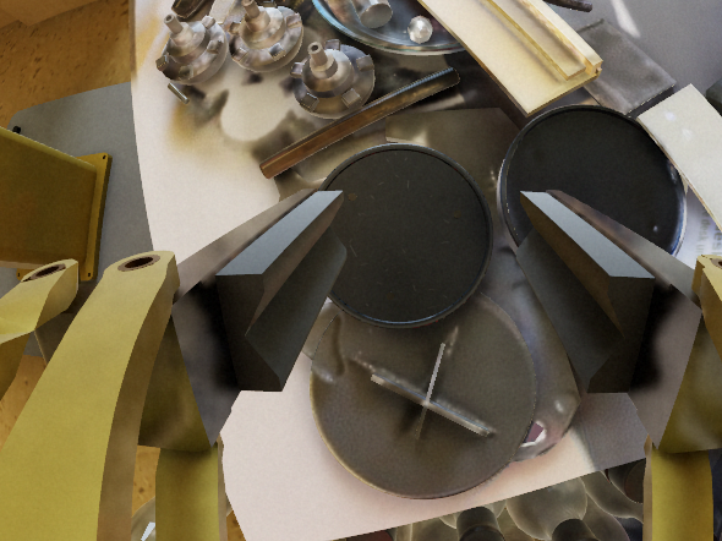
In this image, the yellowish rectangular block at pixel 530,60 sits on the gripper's right.
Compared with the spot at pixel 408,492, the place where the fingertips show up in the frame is higher.
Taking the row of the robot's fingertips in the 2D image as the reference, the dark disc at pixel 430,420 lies below it.
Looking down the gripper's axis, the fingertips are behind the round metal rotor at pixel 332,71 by 77 millimetres.
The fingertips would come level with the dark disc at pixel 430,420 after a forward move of 26 millimetres.
